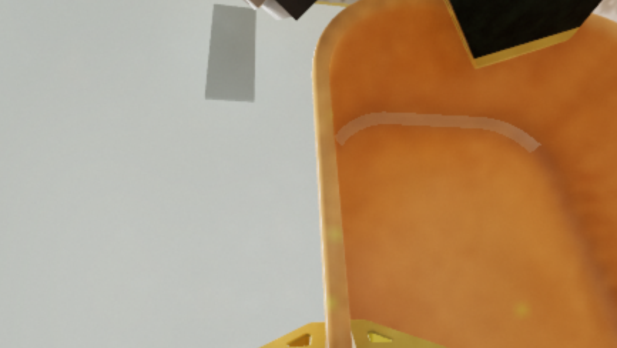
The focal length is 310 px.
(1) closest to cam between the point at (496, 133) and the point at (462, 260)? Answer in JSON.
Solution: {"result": "point at (462, 260)"}
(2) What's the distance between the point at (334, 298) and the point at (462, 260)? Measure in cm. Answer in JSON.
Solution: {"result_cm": 10}
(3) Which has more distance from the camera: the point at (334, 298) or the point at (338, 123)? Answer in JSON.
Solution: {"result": "point at (338, 123)"}
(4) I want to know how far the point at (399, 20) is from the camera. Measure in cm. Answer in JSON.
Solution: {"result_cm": 14}
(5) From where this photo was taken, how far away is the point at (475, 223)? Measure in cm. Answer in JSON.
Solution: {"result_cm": 16}
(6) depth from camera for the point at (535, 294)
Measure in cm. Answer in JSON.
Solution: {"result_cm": 14}
